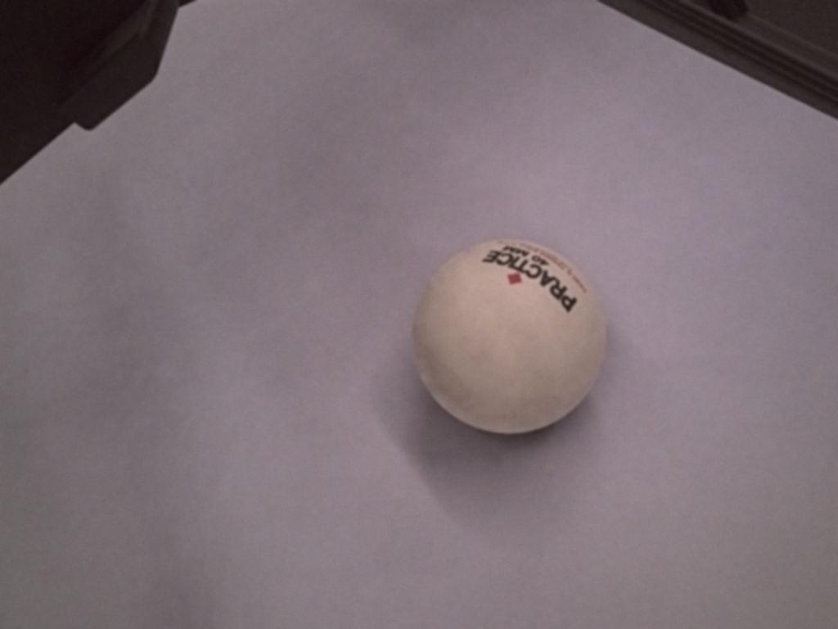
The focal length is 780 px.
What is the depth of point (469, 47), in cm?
27.2
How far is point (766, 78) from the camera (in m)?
1.29
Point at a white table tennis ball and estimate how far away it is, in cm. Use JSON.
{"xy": [477, 333], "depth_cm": 14.4}
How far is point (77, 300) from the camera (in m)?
0.22
